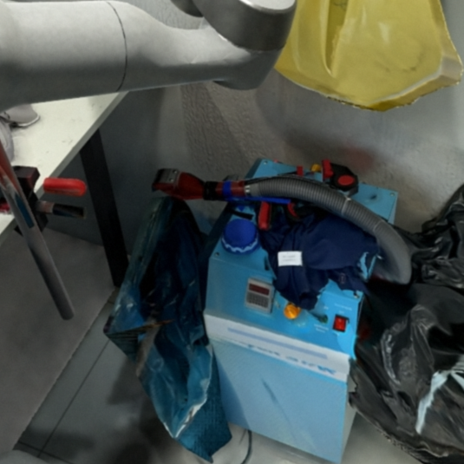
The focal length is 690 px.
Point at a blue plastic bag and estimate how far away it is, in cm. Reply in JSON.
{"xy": [176, 379], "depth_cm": 150.3}
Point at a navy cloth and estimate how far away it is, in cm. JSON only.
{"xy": [310, 238], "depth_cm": 122.0}
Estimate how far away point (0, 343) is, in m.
1.878
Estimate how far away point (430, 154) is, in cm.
135.8
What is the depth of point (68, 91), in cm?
61.6
